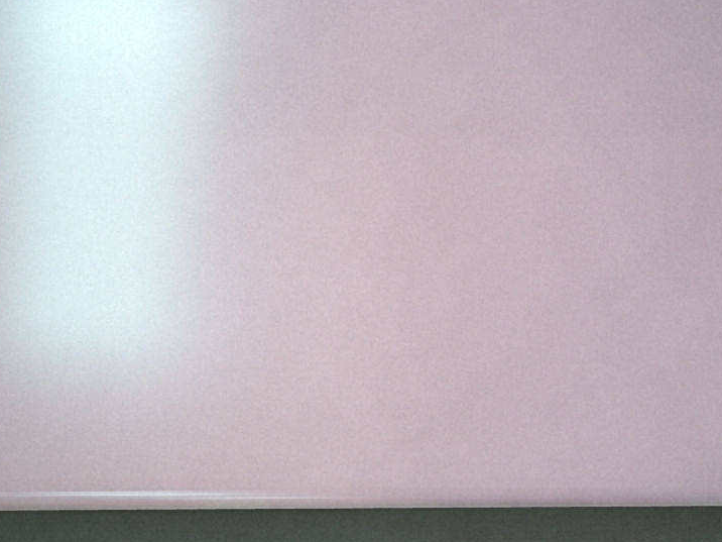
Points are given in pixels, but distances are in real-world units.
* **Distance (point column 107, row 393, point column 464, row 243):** 7.0 centimetres
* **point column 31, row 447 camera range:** 20.1 centimetres
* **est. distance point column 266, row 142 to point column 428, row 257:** 3.6 centimetres
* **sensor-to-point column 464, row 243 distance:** 20.2 centimetres
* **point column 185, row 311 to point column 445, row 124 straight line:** 5.9 centimetres
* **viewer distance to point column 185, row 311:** 20.2 centimetres
